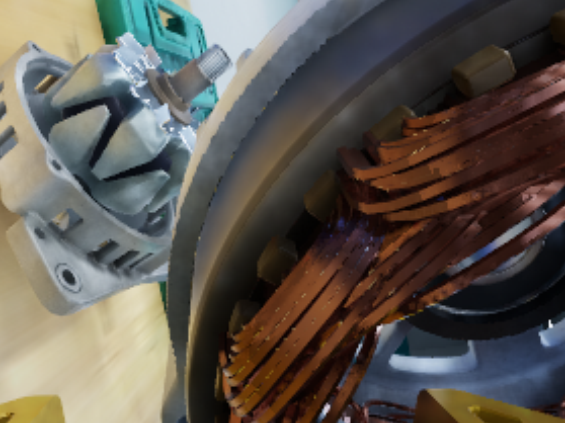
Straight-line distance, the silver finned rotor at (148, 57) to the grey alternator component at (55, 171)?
10.8 cm

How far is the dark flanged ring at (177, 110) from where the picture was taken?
31.5 cm

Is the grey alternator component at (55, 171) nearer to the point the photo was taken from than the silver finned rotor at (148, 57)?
yes

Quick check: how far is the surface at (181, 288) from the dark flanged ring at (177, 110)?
23.1 cm

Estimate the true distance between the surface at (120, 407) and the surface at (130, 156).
20.9 cm

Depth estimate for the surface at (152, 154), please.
29.0 cm

